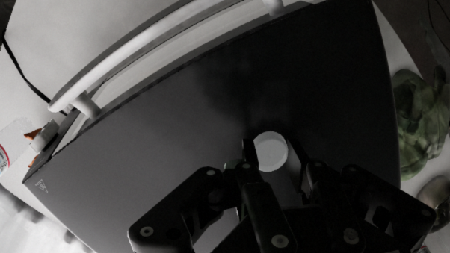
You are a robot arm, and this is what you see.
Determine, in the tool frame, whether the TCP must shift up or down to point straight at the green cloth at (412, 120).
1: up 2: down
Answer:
2
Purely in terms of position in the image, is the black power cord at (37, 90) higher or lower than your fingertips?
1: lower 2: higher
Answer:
2
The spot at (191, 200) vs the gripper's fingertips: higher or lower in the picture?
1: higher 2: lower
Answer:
2
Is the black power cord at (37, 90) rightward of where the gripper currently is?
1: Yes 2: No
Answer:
2
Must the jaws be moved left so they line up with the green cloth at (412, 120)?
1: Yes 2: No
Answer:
2
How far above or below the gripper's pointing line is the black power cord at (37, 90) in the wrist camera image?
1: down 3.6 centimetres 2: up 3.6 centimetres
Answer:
2
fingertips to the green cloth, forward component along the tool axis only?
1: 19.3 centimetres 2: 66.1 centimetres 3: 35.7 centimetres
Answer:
1
